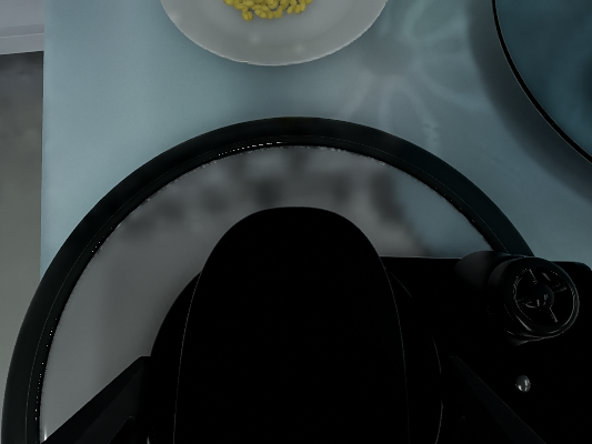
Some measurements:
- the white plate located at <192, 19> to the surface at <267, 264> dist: 7.4 in
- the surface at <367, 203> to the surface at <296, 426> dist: 3.6 in
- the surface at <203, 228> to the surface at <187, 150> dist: 1.6 in
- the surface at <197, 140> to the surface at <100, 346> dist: 3.8 in
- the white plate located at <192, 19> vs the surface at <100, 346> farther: the white plate located at <192, 19>
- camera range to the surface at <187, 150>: 6.2 in
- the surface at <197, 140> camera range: 6.2 in
